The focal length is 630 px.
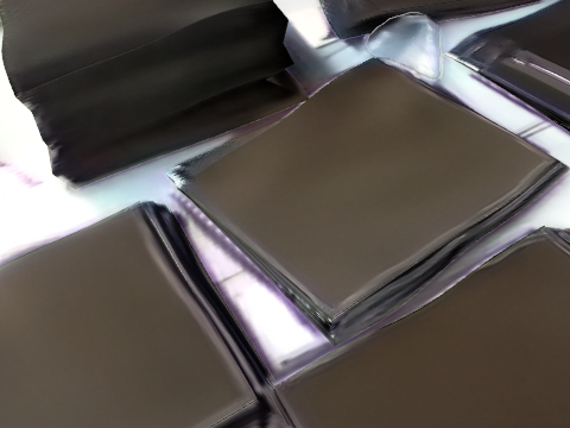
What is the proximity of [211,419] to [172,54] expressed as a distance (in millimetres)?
289

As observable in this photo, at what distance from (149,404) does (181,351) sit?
37 millimetres

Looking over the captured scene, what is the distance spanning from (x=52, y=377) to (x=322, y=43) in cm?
40.8

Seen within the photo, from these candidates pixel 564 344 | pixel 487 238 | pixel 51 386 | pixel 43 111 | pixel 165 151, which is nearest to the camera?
pixel 564 344

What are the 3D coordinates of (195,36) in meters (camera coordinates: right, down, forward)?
(-0.071, -0.141, 0.505)

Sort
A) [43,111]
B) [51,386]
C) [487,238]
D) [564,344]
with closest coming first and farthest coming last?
[564,344] → [51,386] → [487,238] → [43,111]

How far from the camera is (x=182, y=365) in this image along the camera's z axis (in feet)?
1.260

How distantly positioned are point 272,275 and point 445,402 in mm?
147

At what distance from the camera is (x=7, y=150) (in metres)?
0.613

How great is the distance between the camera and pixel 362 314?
395 millimetres

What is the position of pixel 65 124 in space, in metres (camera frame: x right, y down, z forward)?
(-0.174, -0.071, 0.511)

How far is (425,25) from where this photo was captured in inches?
24.09

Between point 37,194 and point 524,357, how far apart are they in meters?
0.416

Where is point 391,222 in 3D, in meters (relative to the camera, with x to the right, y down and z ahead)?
(0.073, 0.006, 0.435)

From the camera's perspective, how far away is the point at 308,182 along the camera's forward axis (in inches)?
19.03

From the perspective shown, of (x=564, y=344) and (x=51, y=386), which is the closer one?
(x=564, y=344)

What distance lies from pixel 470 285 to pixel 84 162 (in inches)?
13.32

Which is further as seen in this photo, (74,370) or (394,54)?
(394,54)

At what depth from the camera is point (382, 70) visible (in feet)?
1.855

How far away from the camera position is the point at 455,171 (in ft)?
1.497

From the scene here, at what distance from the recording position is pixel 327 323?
393 mm

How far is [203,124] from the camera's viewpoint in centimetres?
56.4

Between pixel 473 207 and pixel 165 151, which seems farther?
pixel 165 151
